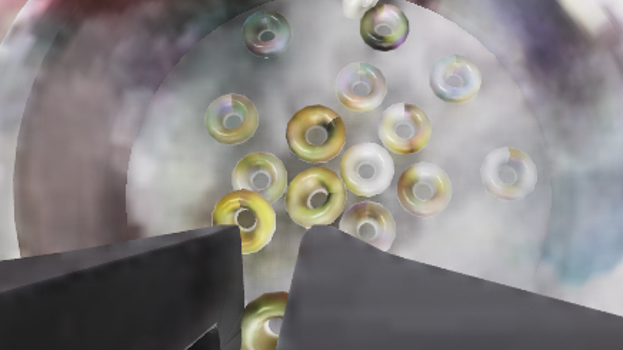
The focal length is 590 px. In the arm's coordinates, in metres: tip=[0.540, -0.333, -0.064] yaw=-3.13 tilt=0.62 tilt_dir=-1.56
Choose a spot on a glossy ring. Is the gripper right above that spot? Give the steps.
Glossy ring: at (302, 182)
Spot straight below the gripper: (294, 286)
Offset right in the picture: about 0.001 m
Offset up in the picture: about 0.017 m
Picture right, in the arm's axes = (cos(yaw), sin(yaw)) = (cos(-3.13), sin(-3.13)) = (-1.000, -0.012)
Picture up, in the arm's axes = (-sin(yaw), cos(yaw)) = (0.012, -1.000)
Move = offset right * picture right + offset up * picture up = 0.001 * (-1.000, -0.012) + 0.017 * (0.012, -1.000) = (-0.001, -0.017) m
Target = tip + move = (0.540, -0.333) + (-0.001, -0.017) = (0.539, -0.350) m
Distance to move = sqrt((-0.001)^2 + (-0.017)^2) = 0.017 m
Lined up (within 0.02 m)? 0.017 < 0.02, so yes
